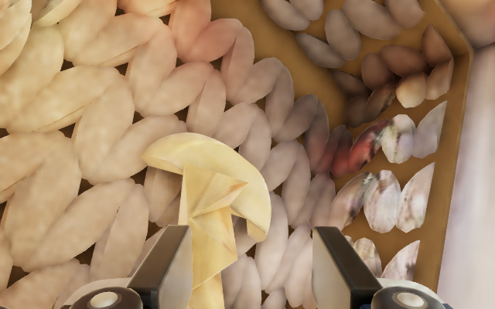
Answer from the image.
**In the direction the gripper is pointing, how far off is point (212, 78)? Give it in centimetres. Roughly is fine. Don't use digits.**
Eight centimetres

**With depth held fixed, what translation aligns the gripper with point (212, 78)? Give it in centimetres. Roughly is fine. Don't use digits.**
Left two centimetres, up six centimetres

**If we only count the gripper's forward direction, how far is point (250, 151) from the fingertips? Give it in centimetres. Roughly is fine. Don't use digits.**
Eight centimetres

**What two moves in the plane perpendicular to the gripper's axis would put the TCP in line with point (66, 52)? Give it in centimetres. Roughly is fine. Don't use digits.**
Left eight centimetres, up seven centimetres

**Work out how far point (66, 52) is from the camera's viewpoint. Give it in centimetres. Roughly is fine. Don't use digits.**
Fourteen centimetres

